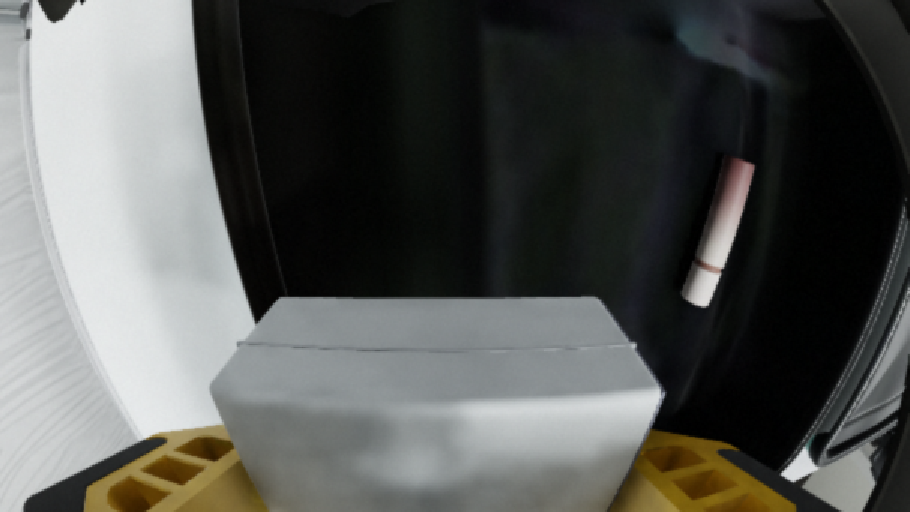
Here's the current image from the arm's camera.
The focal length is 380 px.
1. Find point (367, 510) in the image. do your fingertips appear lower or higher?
higher
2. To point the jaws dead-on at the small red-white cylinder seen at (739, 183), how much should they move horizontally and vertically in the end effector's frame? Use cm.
right 16.0 centimeters; up 6.0 centimeters
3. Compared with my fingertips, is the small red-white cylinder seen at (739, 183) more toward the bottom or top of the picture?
top
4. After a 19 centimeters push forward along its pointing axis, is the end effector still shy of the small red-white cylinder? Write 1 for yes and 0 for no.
0
